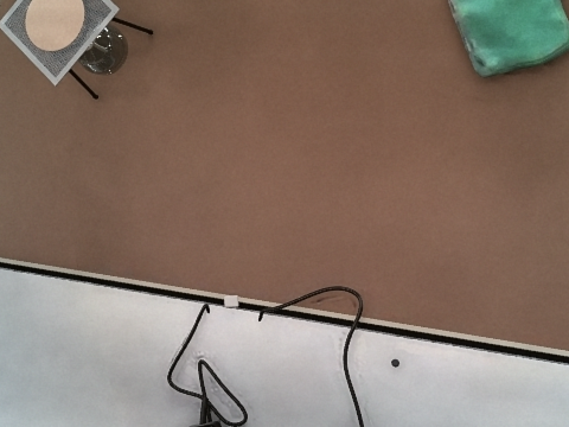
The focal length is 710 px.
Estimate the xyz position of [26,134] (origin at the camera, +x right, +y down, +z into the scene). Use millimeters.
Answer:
(-366, -112, 997)

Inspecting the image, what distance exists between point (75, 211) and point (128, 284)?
0.124 meters

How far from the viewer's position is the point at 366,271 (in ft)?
2.789

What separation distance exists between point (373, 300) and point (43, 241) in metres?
0.465

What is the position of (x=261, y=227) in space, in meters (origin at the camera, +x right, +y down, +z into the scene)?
(-0.029, 0.017, 0.891)

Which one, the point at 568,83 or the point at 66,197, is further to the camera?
the point at 66,197

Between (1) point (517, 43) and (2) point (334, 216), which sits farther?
(2) point (334, 216)

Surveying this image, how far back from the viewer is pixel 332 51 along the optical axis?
0.884 m

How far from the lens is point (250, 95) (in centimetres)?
90.9

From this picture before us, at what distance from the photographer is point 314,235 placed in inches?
34.30

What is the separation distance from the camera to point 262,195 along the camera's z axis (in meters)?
0.894

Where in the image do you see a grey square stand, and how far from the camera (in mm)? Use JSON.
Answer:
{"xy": [51, 26], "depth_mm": 862}

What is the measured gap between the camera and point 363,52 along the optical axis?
2.866 feet

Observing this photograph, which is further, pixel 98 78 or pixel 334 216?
pixel 98 78

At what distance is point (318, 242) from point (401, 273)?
0.108 metres

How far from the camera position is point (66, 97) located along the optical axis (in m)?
0.984

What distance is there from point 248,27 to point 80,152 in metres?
0.288

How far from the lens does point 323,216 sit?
0.870 metres
